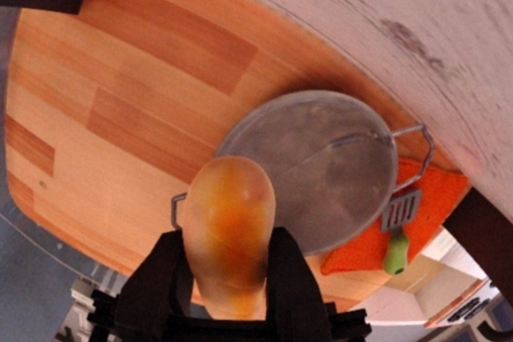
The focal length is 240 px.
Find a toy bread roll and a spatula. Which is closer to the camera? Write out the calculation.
Toy bread roll: pixel (237, 206), depth ≈ 6.9 cm
Spatula: pixel (390, 266), depth ≈ 15.6 cm
Comparison: 6.9 < 15.6
Answer: toy bread roll
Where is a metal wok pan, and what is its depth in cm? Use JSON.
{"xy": [310, 141], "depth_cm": 13.2}
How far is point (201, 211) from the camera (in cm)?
7.1
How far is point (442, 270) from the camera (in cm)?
35.4
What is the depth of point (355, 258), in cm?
17.0
